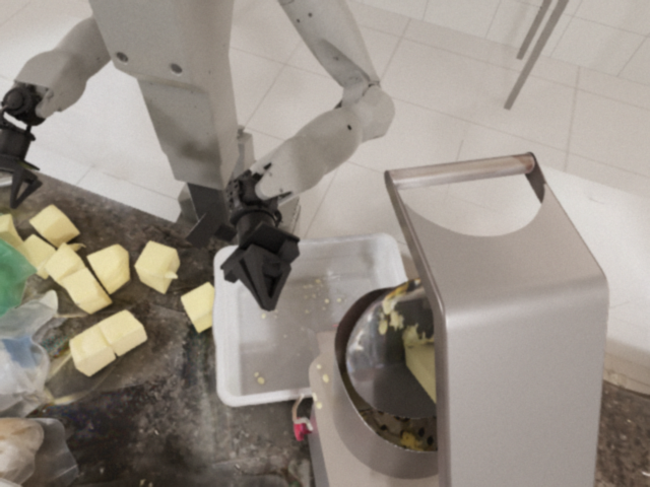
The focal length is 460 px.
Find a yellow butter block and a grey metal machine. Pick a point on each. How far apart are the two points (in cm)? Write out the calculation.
Yellow butter block: at (156, 268), depth: about 105.4 cm
Grey metal machine: at (488, 369), depth: about 30.3 cm
Difference across the image: about 49.6 cm
Depth difference = 105.4 - 30.3 = 75.1 cm
Straight-line distance = sqrt(difference across the image^2 + depth difference^2) = sqrt(49.6^2 + 75.1^2) = 90.0 cm
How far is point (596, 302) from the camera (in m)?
0.307
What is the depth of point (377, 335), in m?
0.466
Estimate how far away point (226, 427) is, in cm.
97.1
